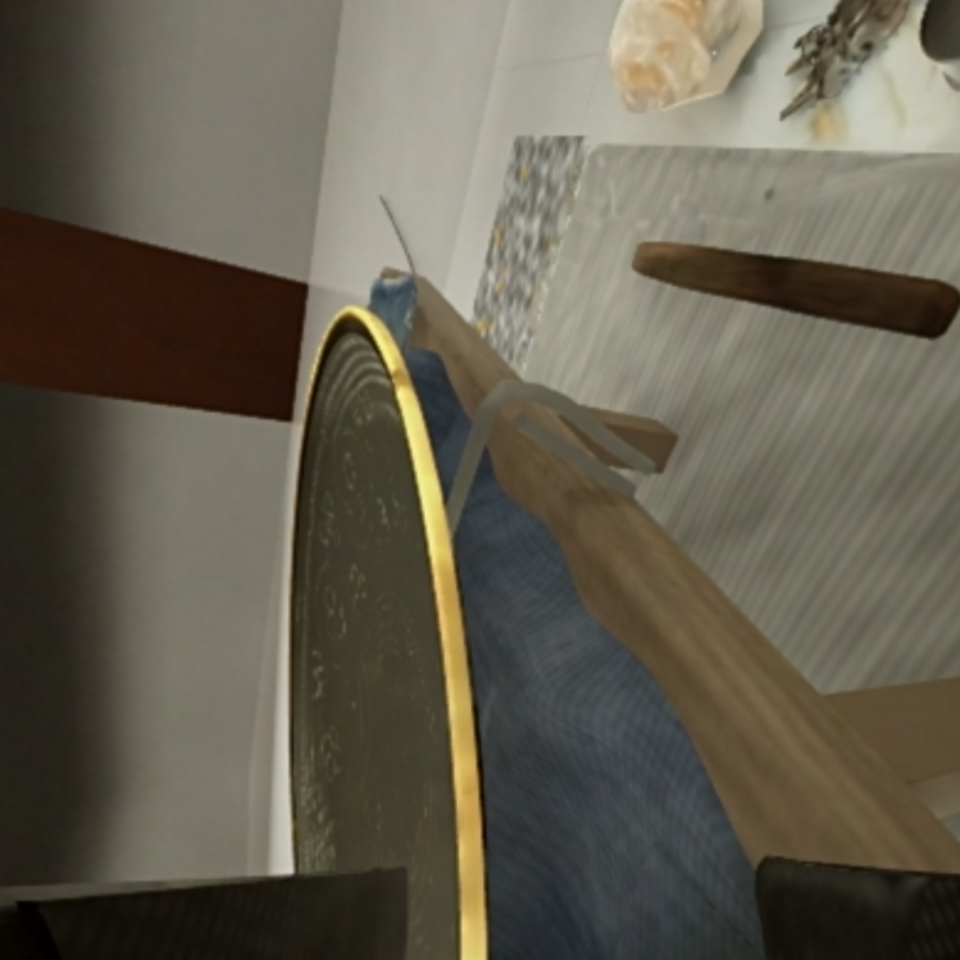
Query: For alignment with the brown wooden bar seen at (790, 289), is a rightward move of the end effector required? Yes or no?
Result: yes
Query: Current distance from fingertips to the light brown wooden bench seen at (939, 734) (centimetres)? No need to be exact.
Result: 21
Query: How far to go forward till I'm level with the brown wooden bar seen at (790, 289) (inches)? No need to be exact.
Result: 11
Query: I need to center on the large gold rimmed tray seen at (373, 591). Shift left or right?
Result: left
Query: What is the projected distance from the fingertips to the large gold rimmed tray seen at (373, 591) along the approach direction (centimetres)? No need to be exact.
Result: 20
